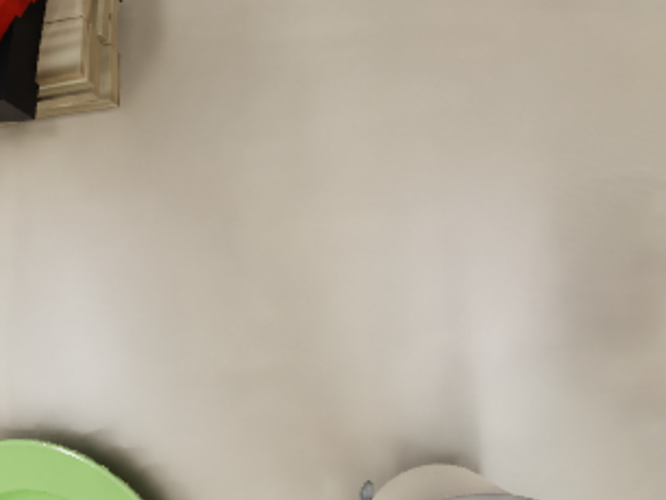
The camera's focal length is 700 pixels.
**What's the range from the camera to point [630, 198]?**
0.253 meters

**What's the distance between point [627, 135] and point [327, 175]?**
0.119 meters

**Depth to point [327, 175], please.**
0.259 meters

